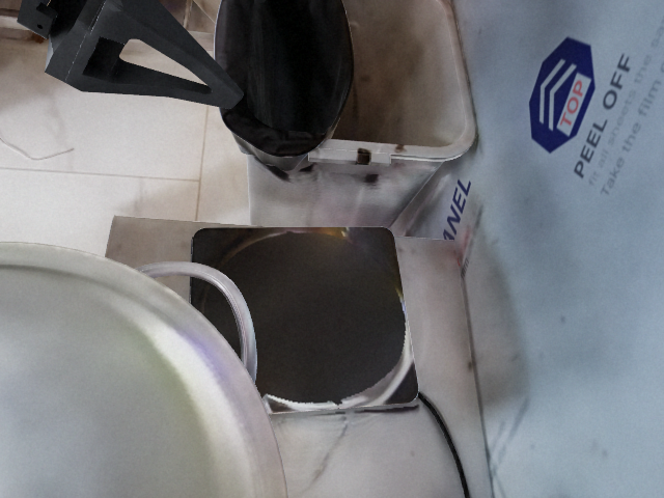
| measured distance the large metal pot at pixel (225, 282) to the surface at (105, 57) | 5.0 inches |
| camera distance the black power cord at pixel (442, 426) minus the large metal pot at pixel (225, 282) | 17.2 inches |
| est. distance the surface at (5, 394) to the black power cord at pixel (442, 426) | 24.4 inches |
| camera-to-surface at (297, 56) distance | 40.0 inches |
| closer one (the surface at (274, 11), the surface at (88, 457)) | The surface at (88, 457) |
| estimated depth of the surface at (5, 394) | 8.1 inches |
| the surface at (221, 357) ↔ the surface at (274, 11) distance | 34.1 inches |
| the surface at (297, 56) to the surface at (143, 377) dist | 36.5 inches |
